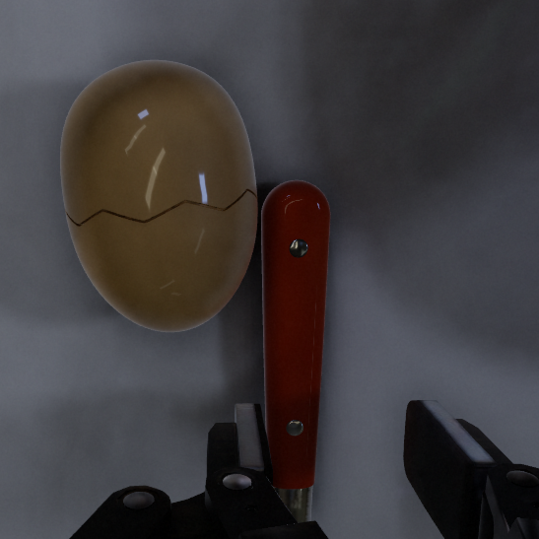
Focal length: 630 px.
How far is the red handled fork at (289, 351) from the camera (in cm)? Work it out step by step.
True size ≈ 1.6 cm
Endpoints: (263, 351), (322, 351)
Size in the image = 322 - 263 = 59 px
Depth = focal length * true size / size in the image = 630 * 1.6 / 59 = 17.1 cm
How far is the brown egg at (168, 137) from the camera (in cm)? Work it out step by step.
True size ≈ 4.0 cm
Endpoints: (60, 153), (245, 126)
Size in the image = sqrt((245 - 60)^2 + (153 - 126)^2) = 187 px
Depth = focal length * true size / size in the image = 630 * 4.0 / 187 = 13.5 cm
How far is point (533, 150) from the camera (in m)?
0.17
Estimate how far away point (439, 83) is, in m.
0.16
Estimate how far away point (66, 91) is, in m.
0.16
